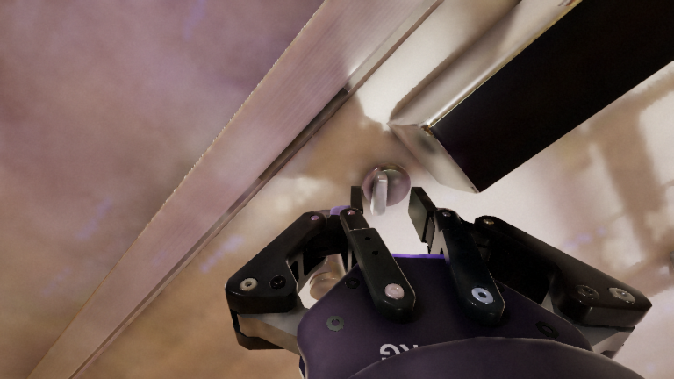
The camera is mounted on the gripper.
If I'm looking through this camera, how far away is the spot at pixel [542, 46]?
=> 11.9 centimetres.
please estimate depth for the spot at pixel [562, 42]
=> 11.9 centimetres.
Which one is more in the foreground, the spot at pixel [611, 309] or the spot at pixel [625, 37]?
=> The spot at pixel [611, 309].
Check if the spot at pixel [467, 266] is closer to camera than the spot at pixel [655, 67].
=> Yep.
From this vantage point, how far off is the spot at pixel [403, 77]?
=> 15.6 centimetres.
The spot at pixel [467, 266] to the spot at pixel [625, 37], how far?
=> 14.8 centimetres.
